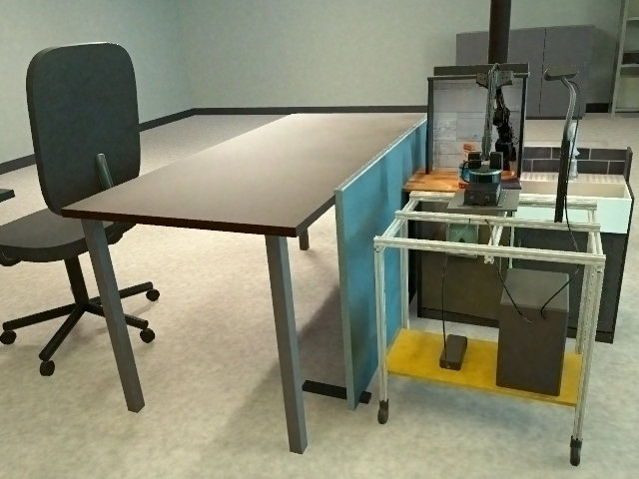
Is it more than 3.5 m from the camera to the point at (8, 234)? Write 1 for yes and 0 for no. 0
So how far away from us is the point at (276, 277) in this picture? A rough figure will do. 1.3 m.
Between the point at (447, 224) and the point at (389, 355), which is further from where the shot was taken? The point at (447, 224).
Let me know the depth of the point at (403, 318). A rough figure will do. 1.8 m.
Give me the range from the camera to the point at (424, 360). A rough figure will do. 1.6 m.
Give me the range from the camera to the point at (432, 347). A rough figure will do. 1.7 m.
